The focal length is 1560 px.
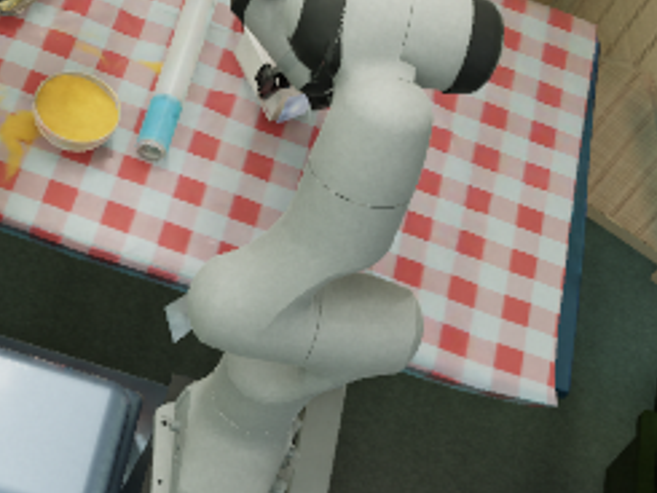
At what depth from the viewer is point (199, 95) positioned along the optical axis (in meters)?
2.192

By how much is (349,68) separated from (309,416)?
1.412m

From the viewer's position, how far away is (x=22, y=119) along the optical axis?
207.9cm

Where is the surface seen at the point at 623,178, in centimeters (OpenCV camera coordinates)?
(58.5, -13.6, 312.3)

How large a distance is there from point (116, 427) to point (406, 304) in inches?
17.12

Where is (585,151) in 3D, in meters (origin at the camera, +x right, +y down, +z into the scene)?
(0.388, -0.144, 2.374)

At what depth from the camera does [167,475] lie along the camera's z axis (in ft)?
6.146

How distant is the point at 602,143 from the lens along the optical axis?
121.58 inches

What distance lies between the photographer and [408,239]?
2183 millimetres

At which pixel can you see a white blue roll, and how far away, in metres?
[151, 132], 2.083 metres

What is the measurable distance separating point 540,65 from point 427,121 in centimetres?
98.4

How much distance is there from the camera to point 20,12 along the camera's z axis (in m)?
2.148

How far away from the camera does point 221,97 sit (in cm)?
220.2

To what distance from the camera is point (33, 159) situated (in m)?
2.054
